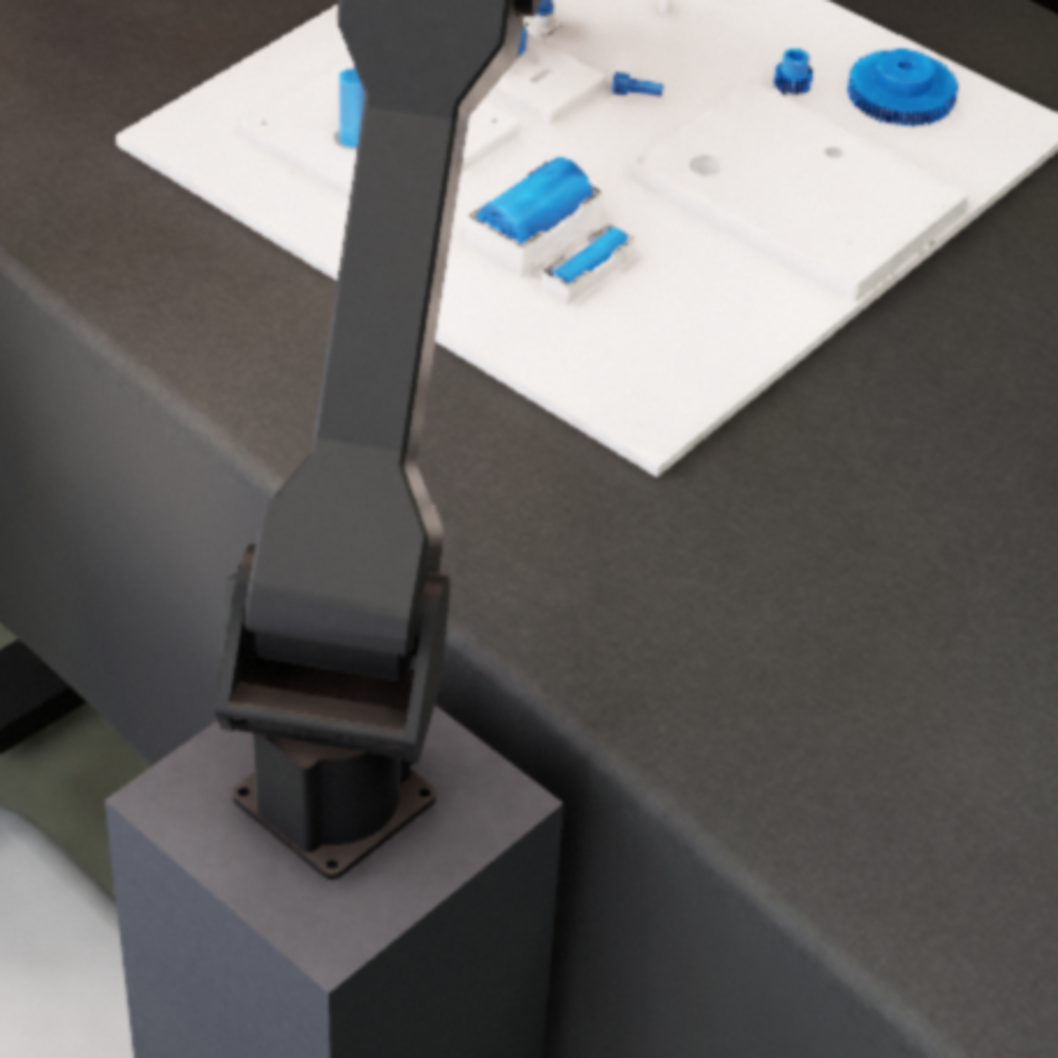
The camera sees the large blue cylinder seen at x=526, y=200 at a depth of 1.37 meters.
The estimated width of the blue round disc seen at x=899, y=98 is 0.06 meters.
